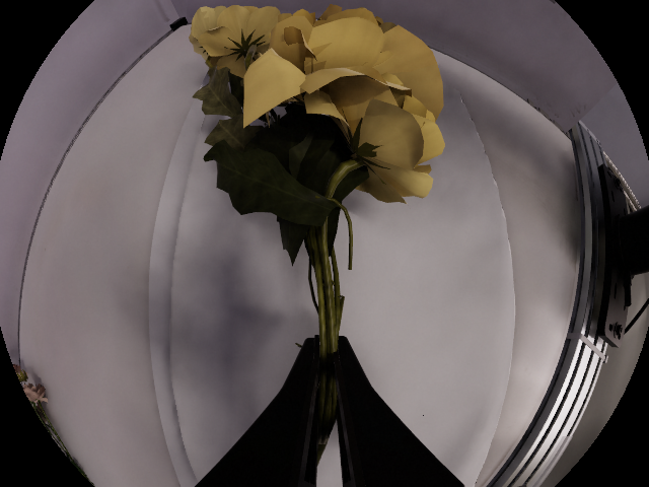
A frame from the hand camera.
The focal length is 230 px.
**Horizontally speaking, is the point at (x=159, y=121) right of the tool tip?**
No

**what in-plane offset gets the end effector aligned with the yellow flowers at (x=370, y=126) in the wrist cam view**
Right: 0.5 in, up: 3.4 in

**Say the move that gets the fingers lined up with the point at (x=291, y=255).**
Left: 0.5 in, up: 1.5 in

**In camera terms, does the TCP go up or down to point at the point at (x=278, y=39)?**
Up

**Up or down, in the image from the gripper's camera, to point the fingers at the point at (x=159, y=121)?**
Up

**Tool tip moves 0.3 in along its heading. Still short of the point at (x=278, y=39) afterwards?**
Yes

